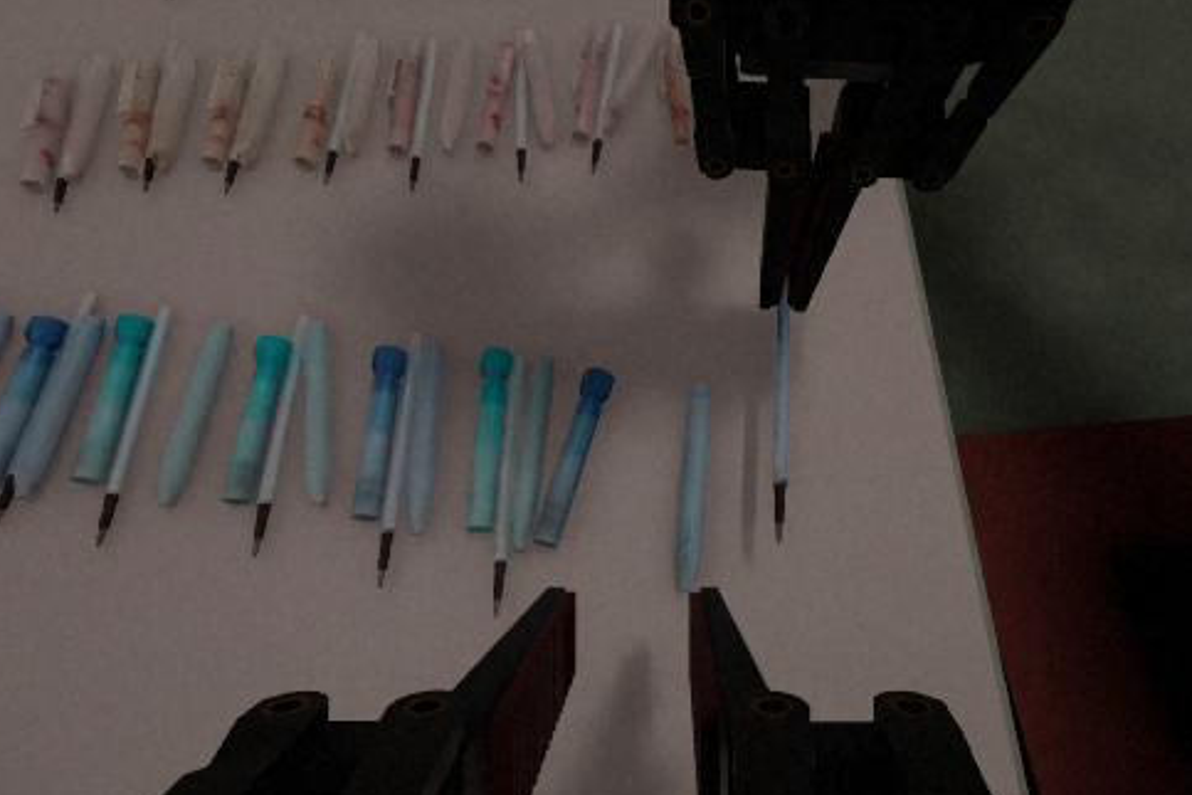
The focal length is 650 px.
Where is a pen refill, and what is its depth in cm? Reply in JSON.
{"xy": [499, 529], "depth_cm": 25.3}
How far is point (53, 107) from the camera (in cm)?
34.3
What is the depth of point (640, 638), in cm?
24.1
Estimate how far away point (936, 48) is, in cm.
14.7
